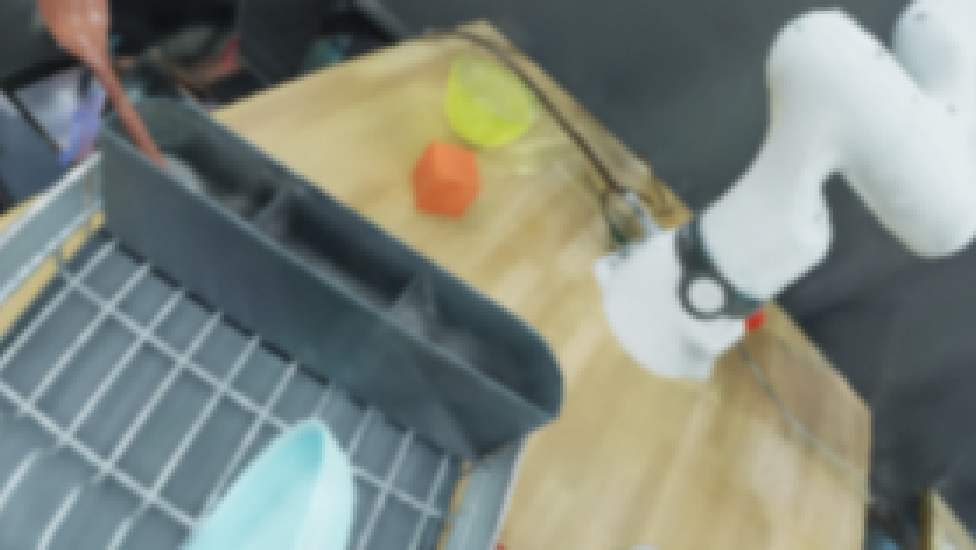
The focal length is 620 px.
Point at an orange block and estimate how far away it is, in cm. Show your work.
Location: (449, 187)
Opposite edges: (437, 213), (454, 147)
Size in the image = sqrt((454 - 437)^2 + (213 - 147)^2) = 68 px
Actual size ≈ 6.6 cm
Distance from the camera = focal length * actual size / size in the image = 620 * 6.6 / 68 = 60.2 cm
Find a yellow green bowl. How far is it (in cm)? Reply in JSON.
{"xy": [484, 96], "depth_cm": 74.4}
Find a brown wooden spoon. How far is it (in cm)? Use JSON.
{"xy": [85, 5], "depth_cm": 25.1}
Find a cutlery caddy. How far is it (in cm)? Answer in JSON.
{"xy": [386, 338], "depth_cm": 32.7}
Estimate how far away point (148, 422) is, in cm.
32.4
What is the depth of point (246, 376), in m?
0.373
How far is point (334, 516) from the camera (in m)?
0.192
